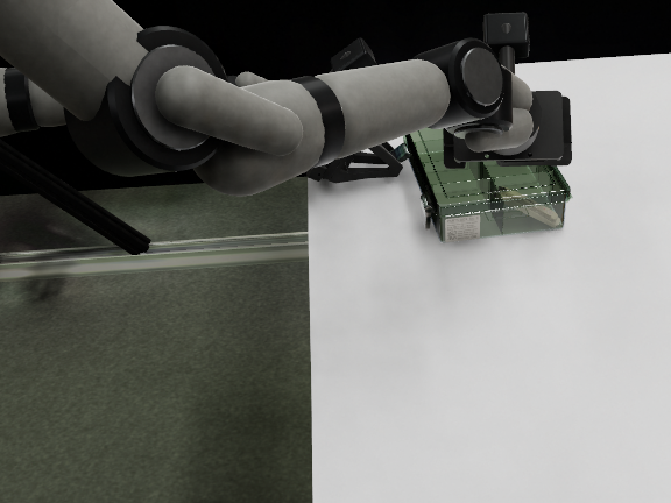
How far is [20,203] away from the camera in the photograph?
258.6cm

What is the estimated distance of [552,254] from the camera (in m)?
1.014

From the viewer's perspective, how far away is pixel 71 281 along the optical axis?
7.483ft

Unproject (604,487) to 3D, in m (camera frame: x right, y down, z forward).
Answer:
(0.194, 0.171, 0.758)

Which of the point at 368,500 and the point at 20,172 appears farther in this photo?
the point at 20,172

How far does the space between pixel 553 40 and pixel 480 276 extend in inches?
56.56

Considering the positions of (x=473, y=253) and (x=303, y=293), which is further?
(x=303, y=293)

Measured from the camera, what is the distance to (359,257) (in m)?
1.030

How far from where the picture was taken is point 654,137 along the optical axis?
120.0 cm

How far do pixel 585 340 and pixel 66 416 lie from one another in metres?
1.252

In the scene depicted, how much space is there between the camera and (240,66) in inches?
93.01

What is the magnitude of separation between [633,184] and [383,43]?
130.8 centimetres

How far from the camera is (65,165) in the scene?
100.24 inches

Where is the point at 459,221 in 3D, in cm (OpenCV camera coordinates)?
(12.2, -2.9, 102.7)

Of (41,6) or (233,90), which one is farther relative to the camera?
(233,90)

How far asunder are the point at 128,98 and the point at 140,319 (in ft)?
5.158

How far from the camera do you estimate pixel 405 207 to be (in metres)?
1.105

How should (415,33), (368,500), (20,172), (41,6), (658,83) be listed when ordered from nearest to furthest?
1. (41,6)
2. (368,500)
3. (658,83)
4. (20,172)
5. (415,33)

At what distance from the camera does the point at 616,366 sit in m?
0.869

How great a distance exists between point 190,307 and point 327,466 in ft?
4.610

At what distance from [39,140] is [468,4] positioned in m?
1.049

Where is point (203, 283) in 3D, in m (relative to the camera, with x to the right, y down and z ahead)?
(-0.282, 0.068, 2.238)

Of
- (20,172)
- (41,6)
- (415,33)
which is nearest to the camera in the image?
(41,6)
